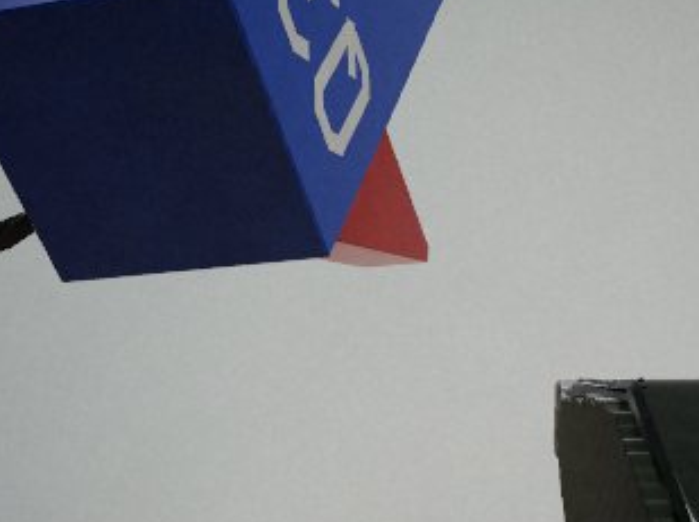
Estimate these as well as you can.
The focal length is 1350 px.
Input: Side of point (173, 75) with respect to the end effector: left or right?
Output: Left!
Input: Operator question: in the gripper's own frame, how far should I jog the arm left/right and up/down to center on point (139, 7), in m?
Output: Aligning the claw with point (139, 7) in the end effector's frame takes 0.013 m left and 0.027 m up.
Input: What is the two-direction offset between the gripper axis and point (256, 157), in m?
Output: The gripper should go 0.004 m left and 0.013 m up.
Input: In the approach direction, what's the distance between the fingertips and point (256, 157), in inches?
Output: 1.1 in from the fingertips.
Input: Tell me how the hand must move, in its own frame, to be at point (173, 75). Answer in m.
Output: The TCP reaches point (173, 75) after a tool-frame translation of 0.011 m left, 0.021 m up and 0.027 m forward.
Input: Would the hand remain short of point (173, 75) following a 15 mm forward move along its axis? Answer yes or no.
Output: Yes
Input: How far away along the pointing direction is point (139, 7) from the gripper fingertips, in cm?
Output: Close to 2.5 cm.
